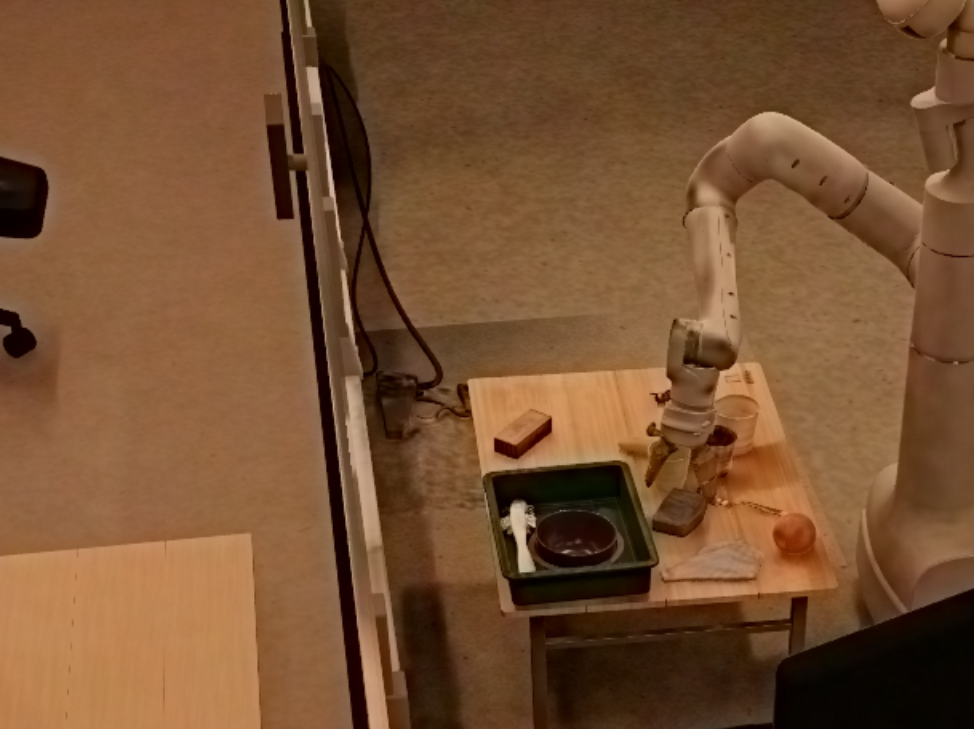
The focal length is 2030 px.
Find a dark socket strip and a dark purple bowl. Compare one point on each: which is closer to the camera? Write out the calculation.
Dark socket strip: pixel (403, 394), depth ≈ 483.5 cm
Dark purple bowl: pixel (584, 549), depth ≈ 358.6 cm
Depths: 358.6 < 483.5
Closer: dark purple bowl
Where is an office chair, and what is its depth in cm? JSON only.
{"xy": [872, 726], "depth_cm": 254.3}
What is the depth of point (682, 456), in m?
3.795
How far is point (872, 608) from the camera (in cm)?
415.6
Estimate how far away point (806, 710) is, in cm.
245.5
